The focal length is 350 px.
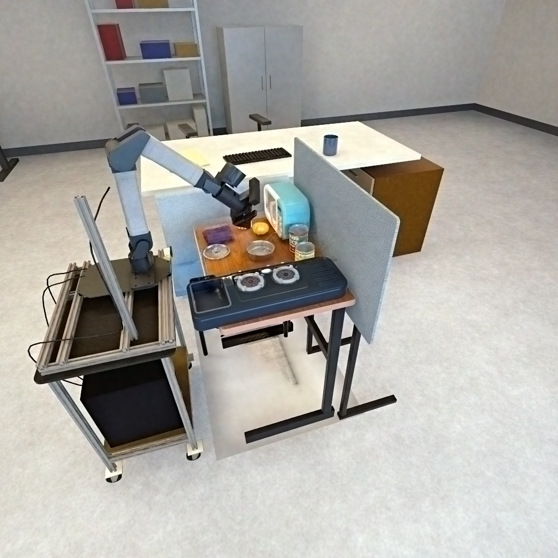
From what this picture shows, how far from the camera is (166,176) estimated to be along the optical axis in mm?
1737

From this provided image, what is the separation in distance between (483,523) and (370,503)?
0.375 m

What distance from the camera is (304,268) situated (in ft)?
3.603

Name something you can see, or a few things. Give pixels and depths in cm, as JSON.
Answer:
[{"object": "purple folded cloth", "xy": [217, 237], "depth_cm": 130.6}, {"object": "black toy stove", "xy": [268, 299], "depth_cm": 98.7}, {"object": "computer keyboard", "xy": [275, 153], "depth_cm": 193.1}]

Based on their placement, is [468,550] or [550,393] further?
[550,393]

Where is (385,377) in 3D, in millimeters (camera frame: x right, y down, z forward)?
(502, 466, 1643)

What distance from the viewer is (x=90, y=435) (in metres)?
1.095

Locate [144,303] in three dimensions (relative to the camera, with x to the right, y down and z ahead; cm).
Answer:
(-43.1, 7.7, 111.4)

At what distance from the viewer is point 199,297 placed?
1.049 meters

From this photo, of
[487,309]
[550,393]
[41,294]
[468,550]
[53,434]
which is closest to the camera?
[468,550]

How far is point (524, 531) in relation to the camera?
3.809 feet

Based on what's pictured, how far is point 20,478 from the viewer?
4.302 feet

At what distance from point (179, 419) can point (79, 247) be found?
188.5 centimetres

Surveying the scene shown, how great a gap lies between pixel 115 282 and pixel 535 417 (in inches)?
67.53

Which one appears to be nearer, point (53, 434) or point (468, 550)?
point (468, 550)

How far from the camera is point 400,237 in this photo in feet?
7.639

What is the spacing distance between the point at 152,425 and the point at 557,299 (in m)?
2.277

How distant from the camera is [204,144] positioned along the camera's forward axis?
2130mm
